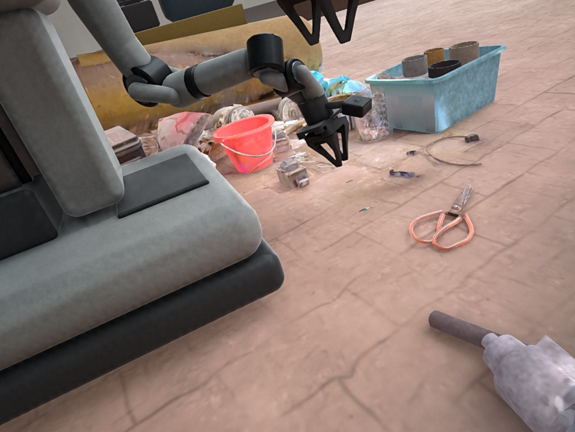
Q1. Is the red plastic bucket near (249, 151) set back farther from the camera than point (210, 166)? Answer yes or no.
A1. yes

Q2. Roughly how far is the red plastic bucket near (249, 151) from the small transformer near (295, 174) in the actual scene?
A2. around 20.1 centimeters

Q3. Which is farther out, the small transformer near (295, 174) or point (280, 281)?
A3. the small transformer near (295, 174)

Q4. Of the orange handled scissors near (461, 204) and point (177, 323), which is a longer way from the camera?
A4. the orange handled scissors near (461, 204)

